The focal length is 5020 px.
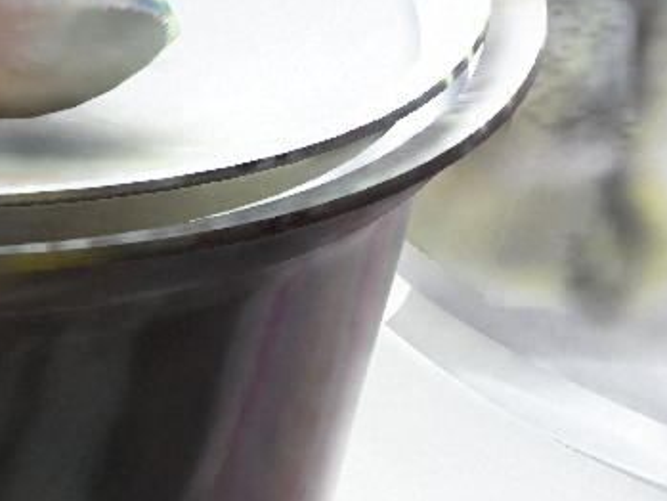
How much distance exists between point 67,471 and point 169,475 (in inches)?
0.71

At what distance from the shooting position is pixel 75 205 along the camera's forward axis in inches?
22.43

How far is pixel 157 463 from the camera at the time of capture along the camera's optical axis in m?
0.600

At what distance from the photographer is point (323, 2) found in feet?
2.184

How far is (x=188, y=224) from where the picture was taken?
22.62 inches

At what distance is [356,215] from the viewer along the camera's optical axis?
60.2 centimetres

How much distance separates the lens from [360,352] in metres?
0.643

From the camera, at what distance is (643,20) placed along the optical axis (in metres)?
0.888

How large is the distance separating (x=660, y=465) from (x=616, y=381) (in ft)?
0.094

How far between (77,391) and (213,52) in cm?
8.2

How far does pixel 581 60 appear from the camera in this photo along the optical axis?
0.894m

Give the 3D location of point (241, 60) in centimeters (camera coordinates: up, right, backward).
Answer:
(2.5, -1.2, -64.9)

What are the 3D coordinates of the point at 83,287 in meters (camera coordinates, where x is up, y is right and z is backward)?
(-0.004, -0.028, -0.569)

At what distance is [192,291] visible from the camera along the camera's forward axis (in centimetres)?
58.7

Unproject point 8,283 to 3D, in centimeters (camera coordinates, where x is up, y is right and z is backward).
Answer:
(-0.4, -3.6, -56.3)
